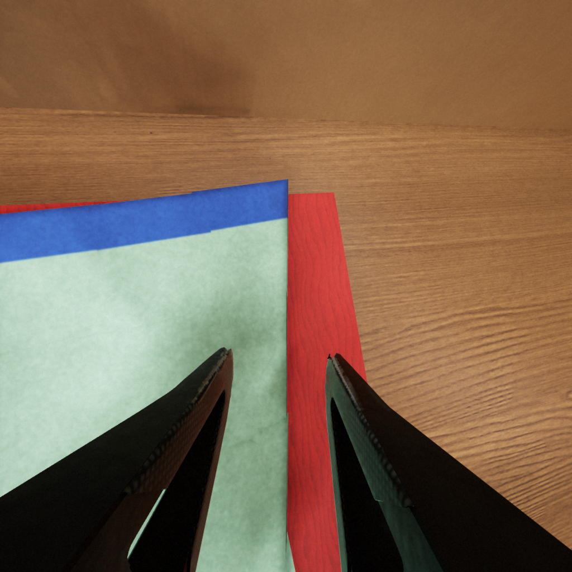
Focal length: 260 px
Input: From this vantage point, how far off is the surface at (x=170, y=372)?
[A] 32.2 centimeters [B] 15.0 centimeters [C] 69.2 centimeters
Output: [B] 15.0 centimeters
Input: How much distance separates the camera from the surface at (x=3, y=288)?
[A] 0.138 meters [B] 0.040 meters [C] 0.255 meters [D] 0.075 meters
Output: [A] 0.138 meters
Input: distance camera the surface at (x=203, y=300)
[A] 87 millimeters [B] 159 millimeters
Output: [B] 159 millimeters
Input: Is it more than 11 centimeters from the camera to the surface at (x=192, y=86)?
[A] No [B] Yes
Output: [B] Yes
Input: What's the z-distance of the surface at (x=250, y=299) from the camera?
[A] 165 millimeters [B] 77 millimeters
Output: [A] 165 millimeters
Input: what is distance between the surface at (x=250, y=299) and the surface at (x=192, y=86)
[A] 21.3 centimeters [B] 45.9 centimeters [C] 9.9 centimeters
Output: [A] 21.3 centimeters
